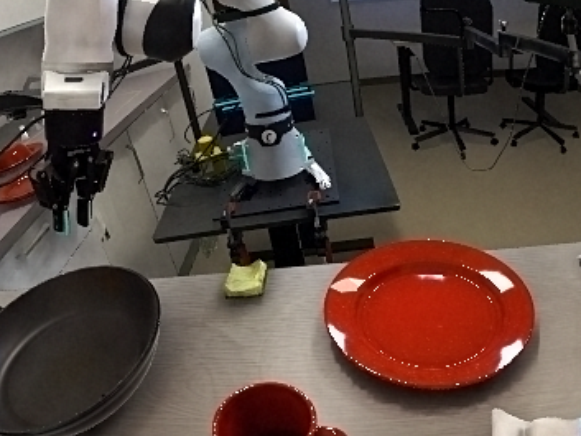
Question: Which is farther out, the red plate located at (455,321) or the yellow green sponge located at (246,280)? Answer in JSON.
Answer: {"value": "yellow green sponge"}

Question: How far is the black frying pan located at (65,390) from me, looking through this camera, in mm? Answer in JSON.
Answer: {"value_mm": 507}

Question: Please tell me whether the spot at pixel (377,239) or the spot at pixel (270,55) is farther from the camera. Answer in JSON.
Answer: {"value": "spot at pixel (377,239)"}

Question: Find the depth of the spot at pixel (13,423). Answer in mm. Answer in JSON.
Answer: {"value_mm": 465}

Question: Looking at this photo, what's the depth of the spot at pixel (112,166), in mm? Answer in JSON.
Answer: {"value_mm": 1605}

